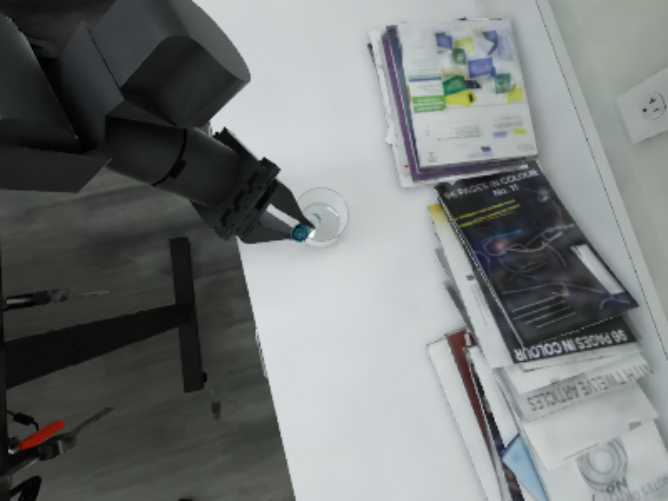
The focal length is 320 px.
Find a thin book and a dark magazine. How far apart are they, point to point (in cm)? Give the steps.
Thin book: at (486, 87), depth ≈ 56.1 cm
Dark magazine: at (531, 237), depth ≈ 52.7 cm
Difference in the image plane ≈ 27.2 cm
Depth difference = 56.1 − 52.7 = 3.4 cm
Distance = √(difference in the image plane² + depth difference²) = √(27.2² + 3.4²) = 27.4 cm
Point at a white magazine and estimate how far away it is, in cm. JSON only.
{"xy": [630, 366], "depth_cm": 46.5}
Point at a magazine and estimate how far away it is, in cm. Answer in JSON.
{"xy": [531, 381], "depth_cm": 44.9}
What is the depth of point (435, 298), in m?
0.550
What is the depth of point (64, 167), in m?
0.164
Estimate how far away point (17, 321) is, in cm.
127.1
